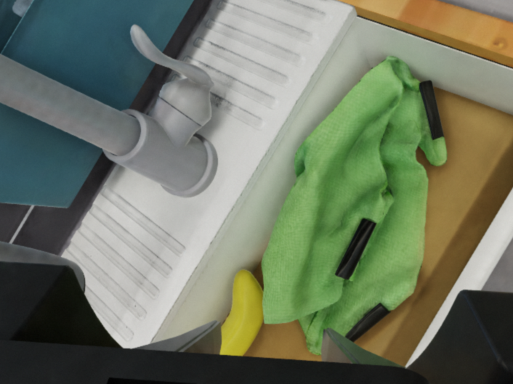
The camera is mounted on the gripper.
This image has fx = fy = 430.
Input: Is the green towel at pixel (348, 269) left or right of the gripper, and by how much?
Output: Right 2.0 inches.
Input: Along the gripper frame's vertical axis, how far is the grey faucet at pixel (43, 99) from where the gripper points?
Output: Up 2.2 inches.
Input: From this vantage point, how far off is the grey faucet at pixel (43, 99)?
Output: ~8.0 inches.
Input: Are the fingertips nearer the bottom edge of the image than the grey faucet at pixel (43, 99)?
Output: Yes.
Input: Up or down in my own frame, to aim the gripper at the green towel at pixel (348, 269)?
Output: Down.
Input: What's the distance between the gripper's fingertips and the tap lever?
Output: ~6.8 inches.
